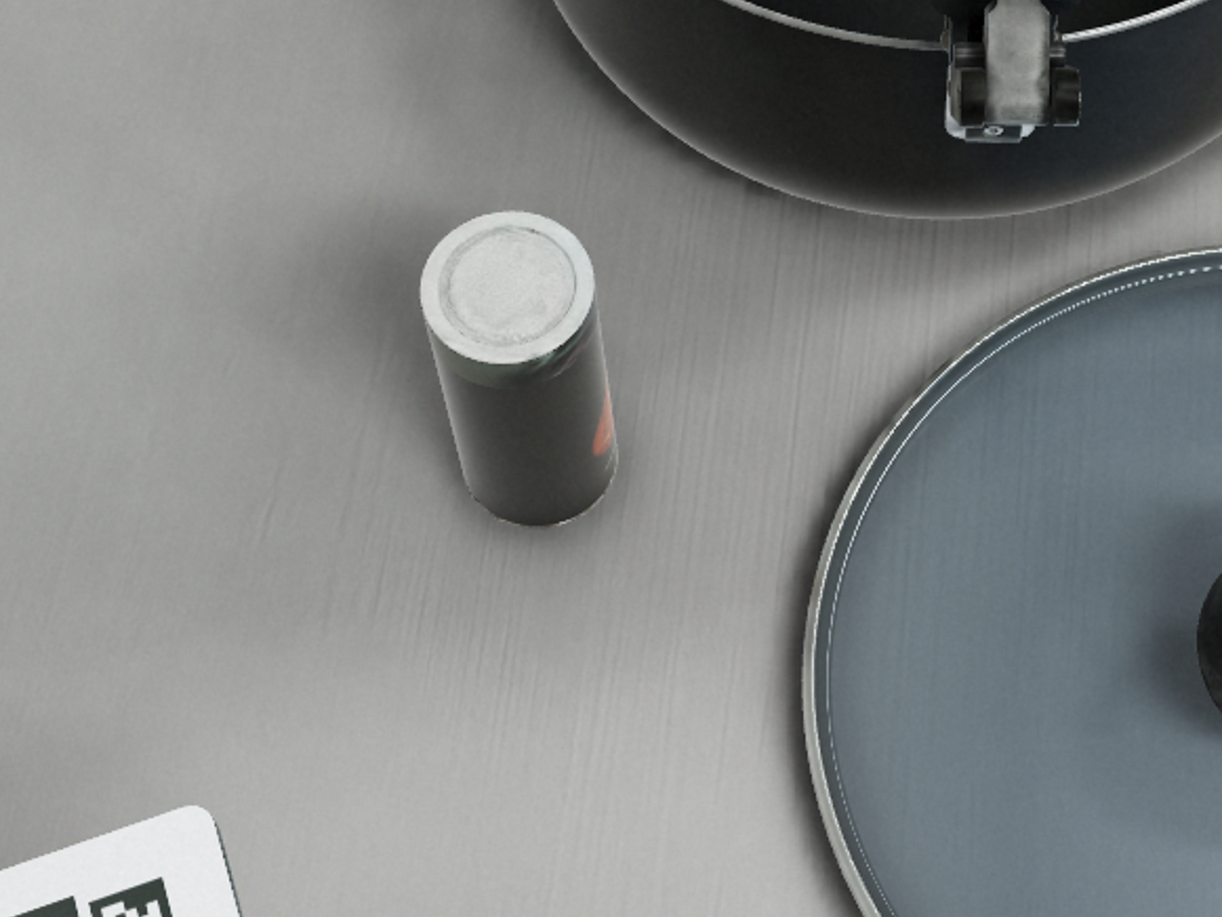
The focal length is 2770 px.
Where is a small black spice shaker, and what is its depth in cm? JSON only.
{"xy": [566, 455], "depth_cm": 67.9}
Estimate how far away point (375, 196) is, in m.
0.761
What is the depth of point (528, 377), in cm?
63.8
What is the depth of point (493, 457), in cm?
67.6
